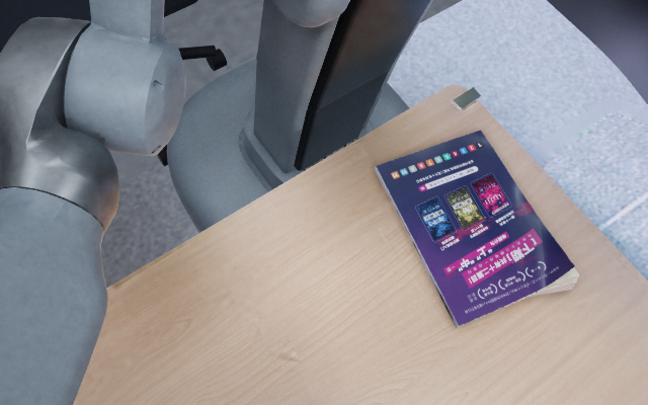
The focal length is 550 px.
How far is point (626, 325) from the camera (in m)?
0.77
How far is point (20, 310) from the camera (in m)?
0.30
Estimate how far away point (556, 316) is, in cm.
76.8
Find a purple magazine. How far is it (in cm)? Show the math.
Position in the image: (458, 246)
Opposite edges: (436, 145), (517, 301)
Apparent size = √((517 - 436)² + (301 - 145)²) = 176 px
Real size ≈ 26.0 cm
Depth = focal length · real size / apparent size = 550 · 26.0 / 176 = 81.2 cm
